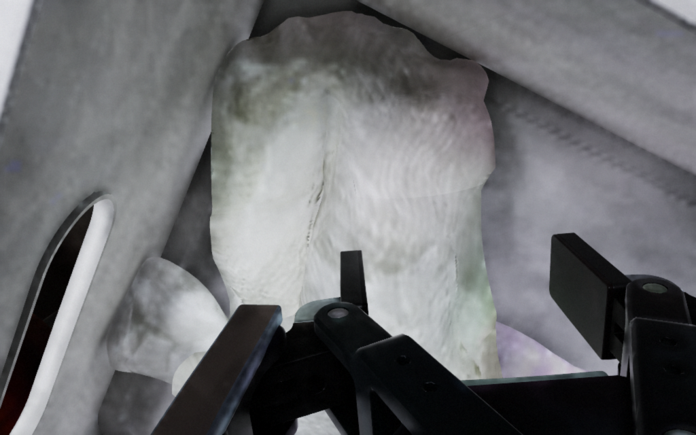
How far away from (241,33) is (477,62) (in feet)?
0.335

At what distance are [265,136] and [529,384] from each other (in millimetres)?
150

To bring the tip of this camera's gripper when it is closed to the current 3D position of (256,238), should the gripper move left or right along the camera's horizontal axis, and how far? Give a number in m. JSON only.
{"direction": "left", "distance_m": 0.075}

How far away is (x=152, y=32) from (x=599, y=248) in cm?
22.4

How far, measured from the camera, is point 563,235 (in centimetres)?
16.3

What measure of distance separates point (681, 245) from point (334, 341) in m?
0.223

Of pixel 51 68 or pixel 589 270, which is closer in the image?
pixel 51 68

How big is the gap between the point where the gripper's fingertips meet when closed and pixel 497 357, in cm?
8.5

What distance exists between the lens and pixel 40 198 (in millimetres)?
114

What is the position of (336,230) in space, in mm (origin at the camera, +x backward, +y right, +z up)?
(-203, -4, -5)

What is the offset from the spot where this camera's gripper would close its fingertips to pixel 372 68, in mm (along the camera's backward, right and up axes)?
(-39, -25, 75)

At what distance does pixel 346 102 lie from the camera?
21.3 cm

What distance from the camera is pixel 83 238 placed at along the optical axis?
3.475 feet

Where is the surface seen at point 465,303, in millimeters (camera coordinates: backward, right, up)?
(-210, 46, -34)

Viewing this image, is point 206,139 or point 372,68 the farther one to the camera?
point 206,139

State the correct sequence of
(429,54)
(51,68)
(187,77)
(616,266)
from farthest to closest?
(616,266) > (429,54) > (187,77) > (51,68)

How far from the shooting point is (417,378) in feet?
0.303

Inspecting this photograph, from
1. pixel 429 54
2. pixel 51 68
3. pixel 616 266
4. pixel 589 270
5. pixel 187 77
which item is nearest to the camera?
pixel 51 68

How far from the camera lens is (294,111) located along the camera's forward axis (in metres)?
0.223

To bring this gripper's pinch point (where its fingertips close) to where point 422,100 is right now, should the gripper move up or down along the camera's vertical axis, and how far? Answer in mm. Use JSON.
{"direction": "up", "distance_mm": 59}

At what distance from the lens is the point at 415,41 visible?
0.763ft

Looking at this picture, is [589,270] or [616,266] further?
[616,266]

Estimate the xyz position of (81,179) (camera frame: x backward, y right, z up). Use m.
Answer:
(-0.130, -0.065, 0.009)

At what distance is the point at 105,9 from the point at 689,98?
0.130 meters

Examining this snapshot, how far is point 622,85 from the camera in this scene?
146 mm

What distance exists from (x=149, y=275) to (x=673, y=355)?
0.643 ft

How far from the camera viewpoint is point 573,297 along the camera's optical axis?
153mm
